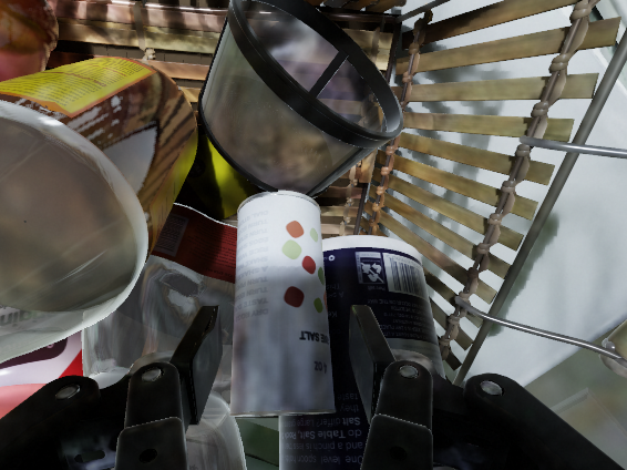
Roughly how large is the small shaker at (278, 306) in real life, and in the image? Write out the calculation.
Actual size ≈ 8.8 cm
Edge pixels: (274, 193), (282, 415)
Size in pixels = √((282 - 274)² + (415 - 193)²) = 222 px
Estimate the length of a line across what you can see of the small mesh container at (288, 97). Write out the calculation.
Actual size ≈ 7.4 cm
Edge pixels: (225, 15), (345, 172)
Size in pixels = √((345 - 225)² + (172 - 15)²) = 198 px
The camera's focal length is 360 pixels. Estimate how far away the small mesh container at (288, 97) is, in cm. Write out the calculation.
Distance = focal length · actual size / size in pixels = 360 · 7.4 / 198 = 13.5 cm
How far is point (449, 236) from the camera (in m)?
0.20
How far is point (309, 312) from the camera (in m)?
0.14
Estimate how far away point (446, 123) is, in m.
0.19
